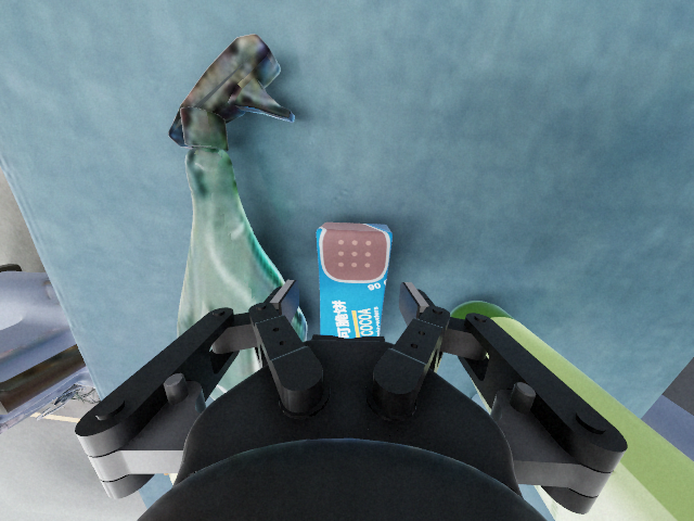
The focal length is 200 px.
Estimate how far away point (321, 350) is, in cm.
7.7
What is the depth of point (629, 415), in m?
0.10
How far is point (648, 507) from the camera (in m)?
0.07
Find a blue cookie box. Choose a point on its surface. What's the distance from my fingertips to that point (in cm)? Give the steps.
Where the fingertips would meet: at (349, 292), depth ≈ 15.3 cm
Blue cookie box: at (349, 271), depth ≈ 15.6 cm
Forward = object depth - fingertip depth = 15.6 - 15.3 = 0.3 cm
Right of the fingertips ≈ 0.1 cm
Down from the fingertips ≈ -1.5 cm
Total distance = sqrt(forward^2 + right^2 + down^2) = sqrt(0.3^2 + 0.1^2 + (-1.5)^2) = 1.5 cm
